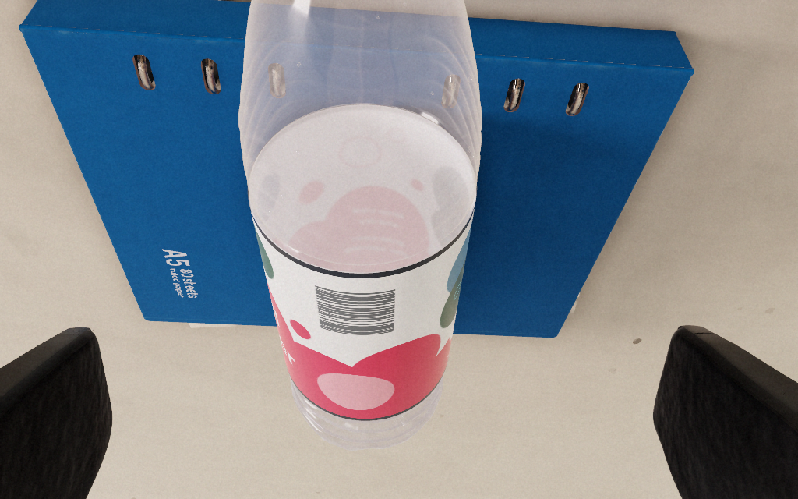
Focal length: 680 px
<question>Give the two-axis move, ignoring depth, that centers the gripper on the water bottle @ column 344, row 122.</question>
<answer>Go 0.3 in to the left and 1.5 in up.</answer>
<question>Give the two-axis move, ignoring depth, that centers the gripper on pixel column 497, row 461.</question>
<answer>Go 2.9 in to the right and 9.7 in down.</answer>
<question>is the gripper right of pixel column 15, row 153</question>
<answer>yep</answer>
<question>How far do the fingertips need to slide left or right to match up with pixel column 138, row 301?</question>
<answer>4.2 in to the left or so.</answer>
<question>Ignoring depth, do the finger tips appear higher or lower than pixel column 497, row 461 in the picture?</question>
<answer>In the picture, the finger tips appear higher than pixel column 497, row 461.</answer>
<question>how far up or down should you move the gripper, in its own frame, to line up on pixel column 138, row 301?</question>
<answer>The up/down offset of pixel column 138, row 301 from the tool axis, in the gripper frame, is 2.8 in down.</answer>
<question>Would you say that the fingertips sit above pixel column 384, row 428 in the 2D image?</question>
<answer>Yep.</answer>
